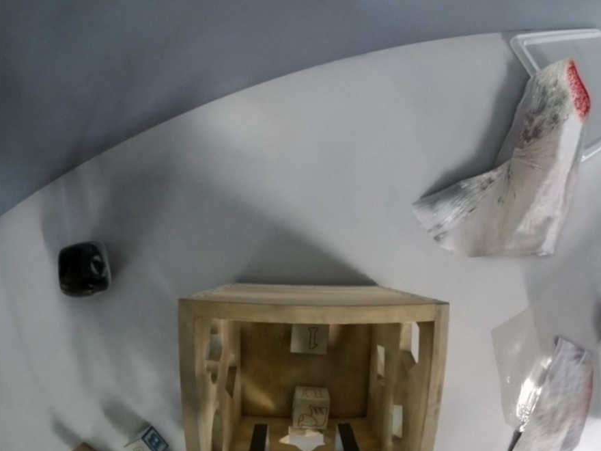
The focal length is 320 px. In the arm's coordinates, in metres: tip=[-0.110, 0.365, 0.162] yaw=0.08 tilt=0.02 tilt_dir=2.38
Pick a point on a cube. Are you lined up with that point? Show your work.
Cube: pixel (313, 408)
Where the gripper would land: (299, 366)
Offset right in the image ≈ 0.011 m
Offset up in the image ≈ -0.031 m
Image right, in the arm's axes = (cos(yaw), sin(yaw)) = (cos(0.08), sin(0.08)) = (0.997, 0.080)
Image up, in the arm's axes = (-sin(yaw), cos(yaw)) = (-0.080, 0.997)
Move = offset right × image right + offset up × image up = 0.011 × (0.997, 0.080) + (-0.031) × (-0.080, 0.997) = (0.013, -0.030) m
Goal = tip + move = (-0.110, 0.365) + (0.013, -0.030) = (-0.097, 0.335) m
Distance to move = √(0.013² + (-0.030)²) = 0.033 m
Lined up (within 0.02 m)? 0.033 ≥ 0.02, so no
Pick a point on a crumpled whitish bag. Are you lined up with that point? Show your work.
Crumpled whitish bag: pixel (484, 203)
Where the gripper would land: (299, 366)
Offset right in the image ≈ 0.189 m
Offset up in the image ≈ 0.152 m
Image right, in the arm's axes = (cos(yaw), sin(yaw)) = (cos(0.08), sin(0.08)) = (0.997, 0.080)
Image up, in the arm's axes = (-sin(yaw), cos(yaw)) = (-0.080, 0.997)
Move = offset right × image right + offset up × image up = 0.189 × (0.997, 0.080) + 0.152 × (-0.080, 0.997) = (0.176, 0.167) m
Goal = tip + move = (-0.110, 0.365) + (0.176, 0.167) = (0.066, 0.532) m
Distance to move = √(0.176² + 0.167²) = 0.243 m
Lined up (within 0.02 m)? 0.243 ≥ 0.02, so no
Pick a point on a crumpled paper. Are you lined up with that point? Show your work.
Crumpled paper: pixel (555, 417)
Where the gripper would land: (299, 366)
Offset right in the image ≈ 0.340 m
Offset up in the image ≈ -0.122 m
Image right, in the arm's axes = (cos(yaw), sin(yaw)) = (cos(0.08), sin(0.08)) = (0.997, 0.080)
Image up, in the arm's axes = (-sin(yaw), cos(yaw)) = (-0.080, 0.997)
Move = offset right × image right + offset up × image up = 0.340 × (0.997, 0.080) + (-0.122) × (-0.080, 0.997) = (0.349, -0.094) m
Goal = tip + move = (-0.110, 0.365) + (0.349, -0.094) = (0.239, 0.271) m
Distance to move = √(0.349² + (-0.094)²) = 0.361 m
Lined up (within 0.02 m)? 0.361 ≥ 0.02, so no
